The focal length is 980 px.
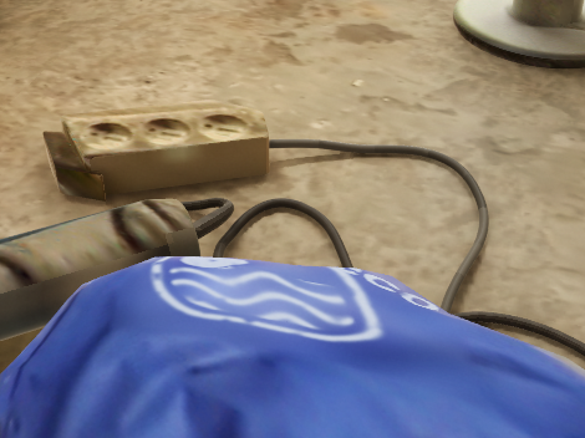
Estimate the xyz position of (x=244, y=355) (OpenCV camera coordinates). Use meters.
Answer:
(-0.024, 0.069, 0.503)

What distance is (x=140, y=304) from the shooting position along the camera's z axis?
1.781 ft

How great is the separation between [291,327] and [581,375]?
155mm

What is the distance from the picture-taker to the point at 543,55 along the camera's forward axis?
0.974 metres

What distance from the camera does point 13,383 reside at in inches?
20.72

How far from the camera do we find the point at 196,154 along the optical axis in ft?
2.610

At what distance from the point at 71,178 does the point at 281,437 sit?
38.8cm

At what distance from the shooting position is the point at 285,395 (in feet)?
1.582

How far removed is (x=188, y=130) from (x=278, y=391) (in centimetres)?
36.8

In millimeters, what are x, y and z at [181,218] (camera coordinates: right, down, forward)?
(-73, 0, 667)

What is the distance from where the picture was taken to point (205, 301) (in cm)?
53.7

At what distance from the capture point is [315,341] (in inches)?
19.97

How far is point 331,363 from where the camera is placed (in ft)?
1.625

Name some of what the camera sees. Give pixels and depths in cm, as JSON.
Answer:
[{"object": "white wire spool", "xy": [539, 31], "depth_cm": 100.6}, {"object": "beige power strip", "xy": [152, 143], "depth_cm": 79.2}]
